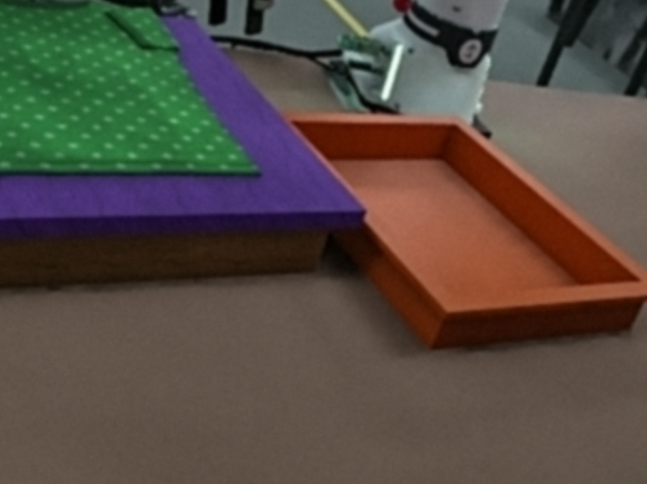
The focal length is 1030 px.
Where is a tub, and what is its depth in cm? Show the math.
Position in the image: (492, 252)
Edges: (301, 113), (570, 336)
Size in the image = √((570 − 301)² + (336 − 113)²) = 349 px
Actual size ≈ 38.8 cm
Depth = focal length × actual size ÷ size in the image = 1030 × 38.8 ÷ 349 = 114.5 cm
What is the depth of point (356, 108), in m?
1.41
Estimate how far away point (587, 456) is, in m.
0.89
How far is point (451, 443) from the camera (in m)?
0.86
